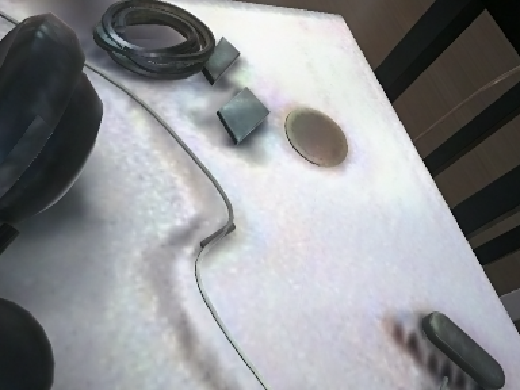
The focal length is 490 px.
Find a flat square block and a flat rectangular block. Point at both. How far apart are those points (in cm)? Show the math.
Flat square block: pixel (243, 107), depth ≈ 37.6 cm
Flat rectangular block: pixel (224, 50), depth ≈ 39.6 cm
Offset in the image plane ≈ 5.2 cm
Depth offset = 39.6 − 37.6 = 2.0 cm
Total distance = √(offset in the image plane² + depth offset²) = √(5.2² + 2.0²) = 5.6 cm
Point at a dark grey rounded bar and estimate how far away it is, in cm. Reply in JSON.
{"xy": [440, 328], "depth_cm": 34.0}
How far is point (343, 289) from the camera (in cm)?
33.7
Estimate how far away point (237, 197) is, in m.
0.339
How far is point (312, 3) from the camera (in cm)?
182.7
